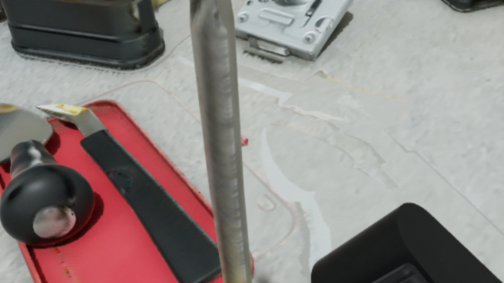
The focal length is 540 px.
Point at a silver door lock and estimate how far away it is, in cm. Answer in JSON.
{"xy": [294, 19], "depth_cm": 34.0}
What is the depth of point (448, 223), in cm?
23.3
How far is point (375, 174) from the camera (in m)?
0.257
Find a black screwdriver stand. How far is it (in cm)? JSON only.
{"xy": [61, 37], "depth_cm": 32.7}
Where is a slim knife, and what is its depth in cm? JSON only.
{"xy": [187, 265], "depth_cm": 20.7}
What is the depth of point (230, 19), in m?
0.068
